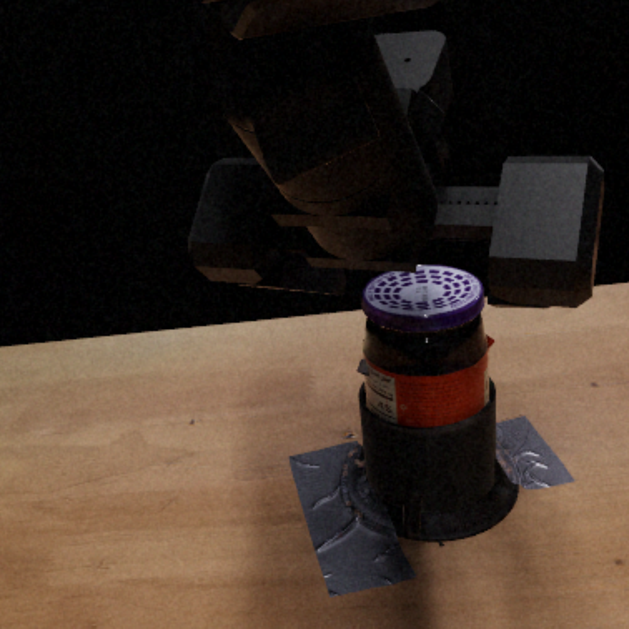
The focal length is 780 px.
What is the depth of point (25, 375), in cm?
67.6
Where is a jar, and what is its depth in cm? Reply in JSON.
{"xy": [436, 391], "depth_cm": 41.9}
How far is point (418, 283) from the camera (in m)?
0.441
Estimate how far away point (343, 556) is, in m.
0.444
